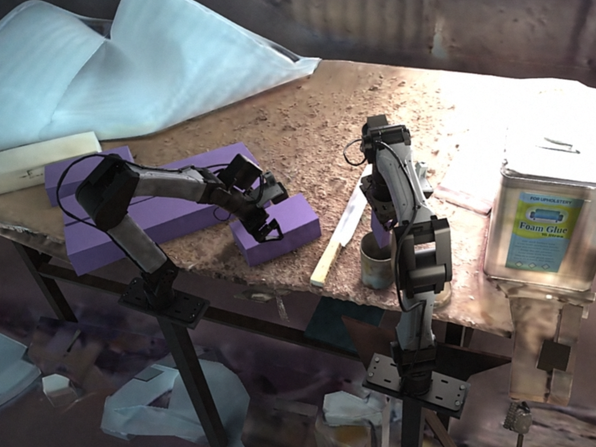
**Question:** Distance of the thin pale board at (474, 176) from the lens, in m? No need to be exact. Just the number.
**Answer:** 1.9

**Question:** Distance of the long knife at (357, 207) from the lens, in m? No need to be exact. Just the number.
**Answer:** 1.8

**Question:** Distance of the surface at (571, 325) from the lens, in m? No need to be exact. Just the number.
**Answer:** 1.5

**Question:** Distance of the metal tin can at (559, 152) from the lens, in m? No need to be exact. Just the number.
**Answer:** 1.4

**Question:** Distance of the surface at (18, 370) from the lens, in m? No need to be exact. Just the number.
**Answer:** 2.6

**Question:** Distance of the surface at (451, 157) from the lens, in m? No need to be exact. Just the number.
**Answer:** 1.9

